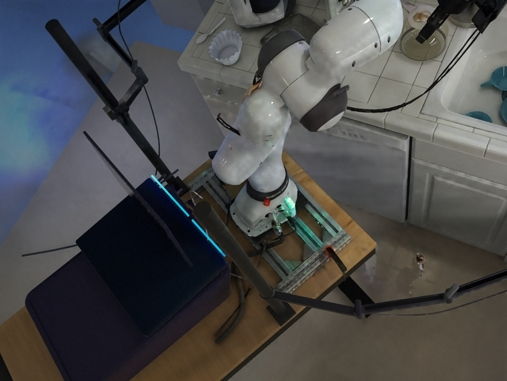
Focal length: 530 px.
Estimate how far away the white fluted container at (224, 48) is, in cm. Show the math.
True size ≈ 12.8 cm
Edges: (220, 62), (231, 29)
Apparent size = √((231 − 220)² + (62 − 29)²) = 35 px
Depth = focal length × true size ÷ apparent size = 530 × 12.8 ÷ 35 = 193.8 cm
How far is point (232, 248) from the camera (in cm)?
102.9
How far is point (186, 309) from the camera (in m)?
1.42
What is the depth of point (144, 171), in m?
2.94
